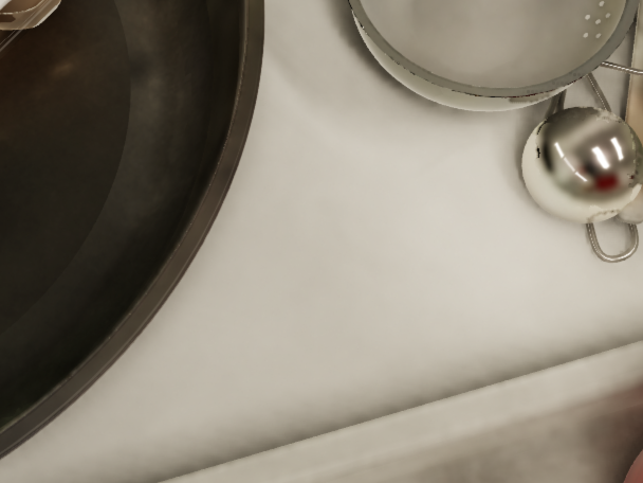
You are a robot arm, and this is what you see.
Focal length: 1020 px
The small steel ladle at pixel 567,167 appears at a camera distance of 13.0 inches.
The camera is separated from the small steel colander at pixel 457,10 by 14.2 inches.
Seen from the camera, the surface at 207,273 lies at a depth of 13.1 inches.
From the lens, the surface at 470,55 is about 14.0 inches away.
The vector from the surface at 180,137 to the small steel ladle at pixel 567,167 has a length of 5.0 inches.
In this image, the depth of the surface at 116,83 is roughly 13.7 inches.
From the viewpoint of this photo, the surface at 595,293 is 13.3 inches away.
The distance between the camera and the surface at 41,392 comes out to 11.7 inches.
